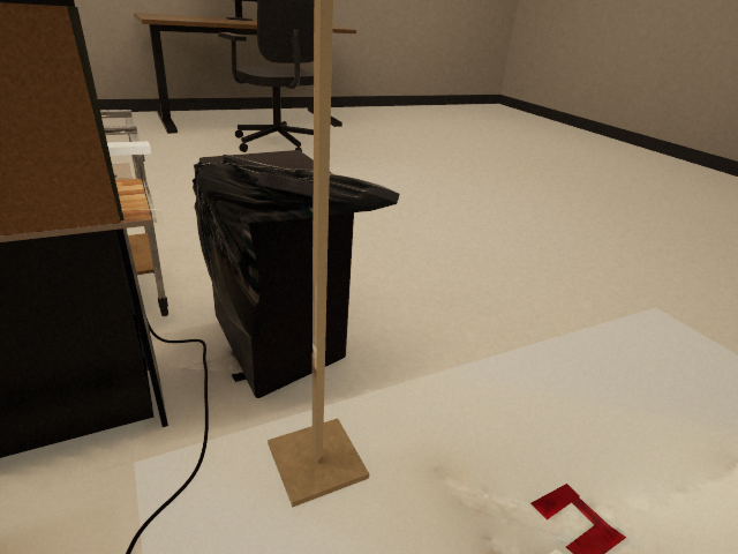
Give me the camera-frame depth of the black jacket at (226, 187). 104.3 cm
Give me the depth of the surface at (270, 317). 118.5 cm
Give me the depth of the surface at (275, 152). 142.8 cm
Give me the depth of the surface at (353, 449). 113.5 cm
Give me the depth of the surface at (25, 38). 72.4 cm
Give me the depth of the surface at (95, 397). 105.6 cm
